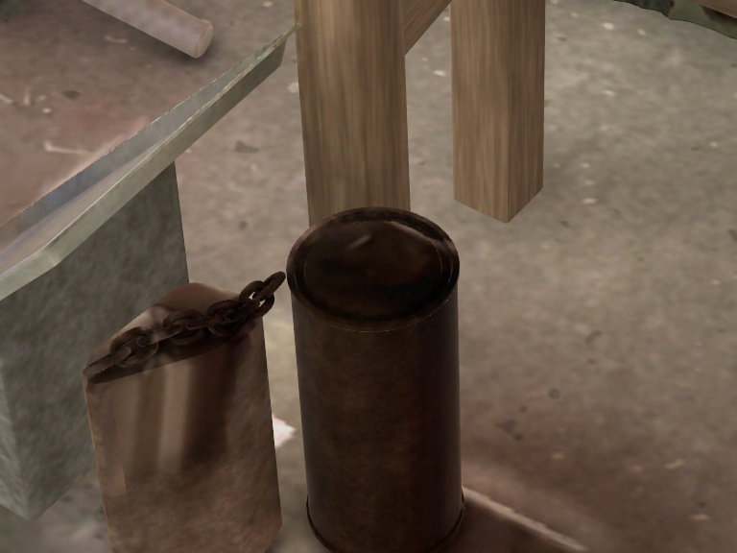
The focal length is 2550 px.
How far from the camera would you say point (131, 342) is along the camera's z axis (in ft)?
4.729

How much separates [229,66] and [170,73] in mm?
45

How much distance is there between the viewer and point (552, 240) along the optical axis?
178.2 cm

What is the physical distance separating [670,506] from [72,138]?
0.550 meters

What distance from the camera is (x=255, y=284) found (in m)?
1.450

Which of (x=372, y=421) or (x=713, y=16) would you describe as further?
(x=713, y=16)

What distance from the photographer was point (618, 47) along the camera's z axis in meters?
1.931

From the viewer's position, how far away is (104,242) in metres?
1.547

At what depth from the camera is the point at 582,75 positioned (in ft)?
6.263

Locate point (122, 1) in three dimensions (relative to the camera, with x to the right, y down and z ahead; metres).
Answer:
(-0.186, -0.208, 1.931)

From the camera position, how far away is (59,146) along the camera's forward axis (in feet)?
6.148

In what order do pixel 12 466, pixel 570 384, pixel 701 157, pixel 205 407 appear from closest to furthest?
1. pixel 205 407
2. pixel 12 466
3. pixel 570 384
4. pixel 701 157

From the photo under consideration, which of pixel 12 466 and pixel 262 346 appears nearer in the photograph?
pixel 262 346

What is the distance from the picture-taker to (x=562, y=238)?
1.783m

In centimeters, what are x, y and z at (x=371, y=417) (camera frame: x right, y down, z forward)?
(0.2, 8.2, 148.5)

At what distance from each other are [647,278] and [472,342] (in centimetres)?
13.4

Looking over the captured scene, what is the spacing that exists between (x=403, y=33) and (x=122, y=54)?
483 millimetres
